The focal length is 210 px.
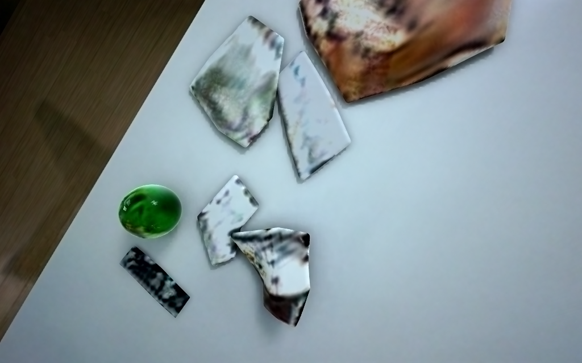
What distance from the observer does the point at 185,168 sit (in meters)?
0.282

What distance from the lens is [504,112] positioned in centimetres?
22.5

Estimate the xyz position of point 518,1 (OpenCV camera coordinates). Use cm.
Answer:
(23.9, -18.9, 22.2)

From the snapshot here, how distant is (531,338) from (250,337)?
0.311m

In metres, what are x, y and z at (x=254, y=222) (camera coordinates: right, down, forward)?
(-0.046, 0.052, 0.269)

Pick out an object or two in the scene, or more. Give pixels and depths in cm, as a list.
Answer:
- green rounded ornament (157, 216): 23.3 cm
- flat whitish slab (326, 136): 24.8 cm
- flat white mottled fragment (225, 219): 26.6 cm
- dark strip (156, 282): 28.8 cm

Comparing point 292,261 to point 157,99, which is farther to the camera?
point 157,99

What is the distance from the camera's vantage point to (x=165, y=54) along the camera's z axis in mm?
1094

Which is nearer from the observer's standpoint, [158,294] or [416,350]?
[416,350]

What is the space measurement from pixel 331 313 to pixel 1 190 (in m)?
2.048

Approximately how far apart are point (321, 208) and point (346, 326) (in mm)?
145

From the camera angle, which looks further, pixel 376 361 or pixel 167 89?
pixel 167 89

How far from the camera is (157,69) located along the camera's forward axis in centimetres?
110.1

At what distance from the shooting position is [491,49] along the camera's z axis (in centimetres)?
22.6

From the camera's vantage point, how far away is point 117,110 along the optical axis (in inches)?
44.89

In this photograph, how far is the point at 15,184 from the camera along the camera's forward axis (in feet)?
4.103

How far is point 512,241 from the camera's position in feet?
0.741

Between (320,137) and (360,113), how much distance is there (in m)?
0.054
